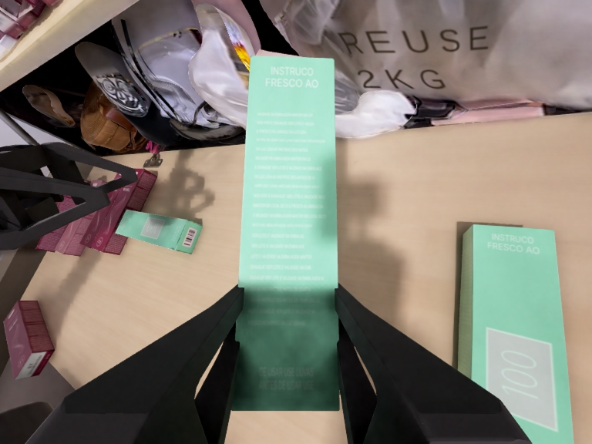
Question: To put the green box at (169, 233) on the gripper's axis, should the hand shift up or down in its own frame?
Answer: Down.

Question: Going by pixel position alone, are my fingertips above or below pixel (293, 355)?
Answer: Above.

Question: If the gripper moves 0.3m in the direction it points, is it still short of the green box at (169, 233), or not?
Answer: No.

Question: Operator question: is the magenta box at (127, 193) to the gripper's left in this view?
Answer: Yes.

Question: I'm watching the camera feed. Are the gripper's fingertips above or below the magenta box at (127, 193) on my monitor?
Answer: Below.

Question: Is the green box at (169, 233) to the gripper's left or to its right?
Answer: Left.

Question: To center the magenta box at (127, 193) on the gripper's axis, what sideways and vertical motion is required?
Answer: Left: 0.323m and down: 0.042m.

